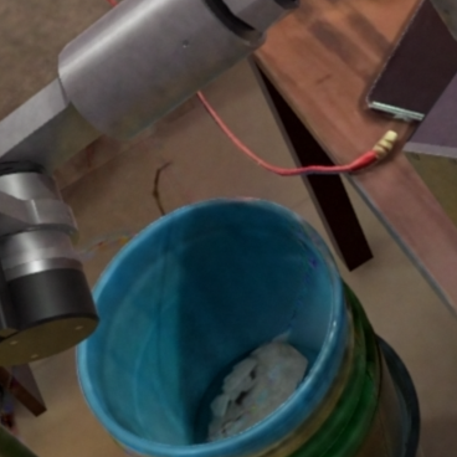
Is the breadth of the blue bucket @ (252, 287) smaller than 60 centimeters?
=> Yes
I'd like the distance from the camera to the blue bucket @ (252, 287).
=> 117.8 centimeters
